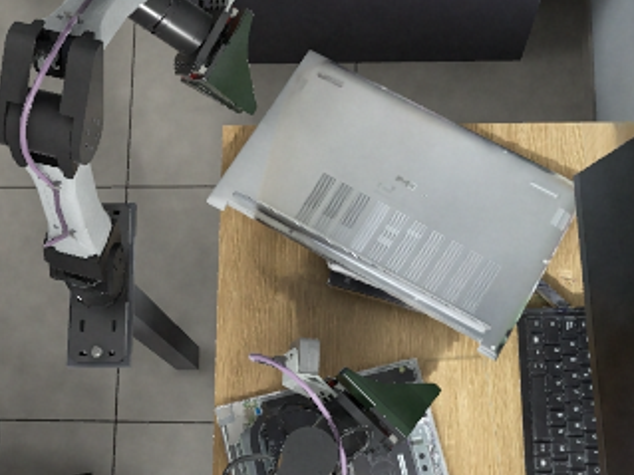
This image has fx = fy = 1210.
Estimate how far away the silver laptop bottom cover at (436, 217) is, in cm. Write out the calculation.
Real span: about 39.4 cm
Opposite edges: (261, 121), (542, 275)
Span in the image = sqrt((542 - 261)^2 + (275 - 121)^2) = 320 px
Distance from the camera = focal length * real span / span in the image = 1210 * 39.4 / 320 = 149.0 cm
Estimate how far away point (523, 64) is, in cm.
233.8
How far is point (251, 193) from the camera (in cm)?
149.1
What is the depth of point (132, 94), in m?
2.399
